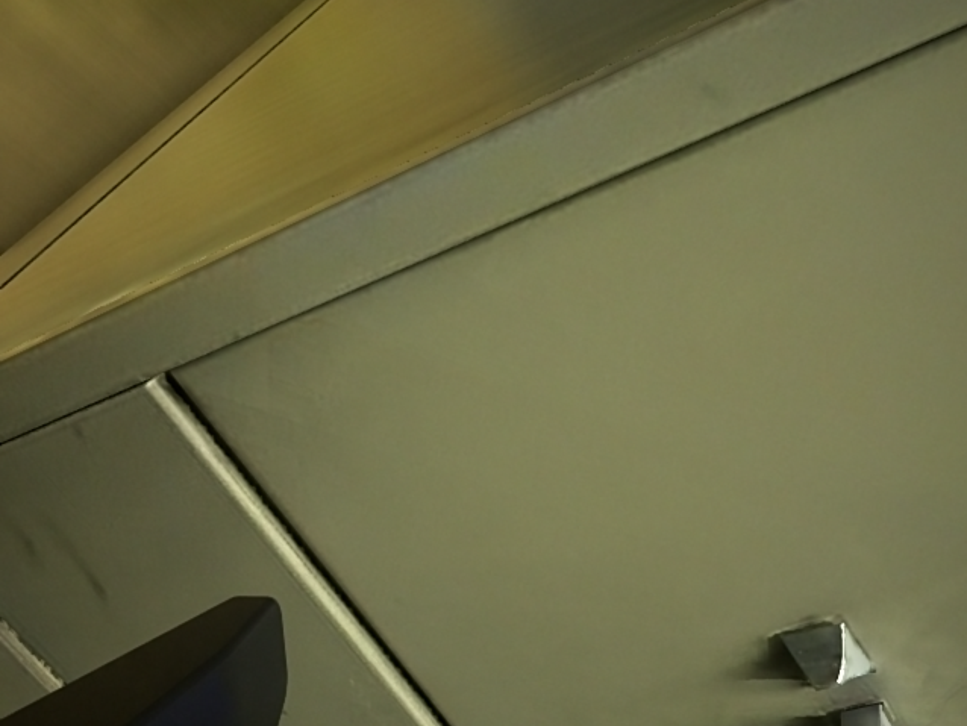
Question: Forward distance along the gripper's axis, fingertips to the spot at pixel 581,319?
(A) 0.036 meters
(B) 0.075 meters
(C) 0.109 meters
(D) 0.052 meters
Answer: (C) 0.109 meters

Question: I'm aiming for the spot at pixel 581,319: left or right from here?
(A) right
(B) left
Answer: (B) left

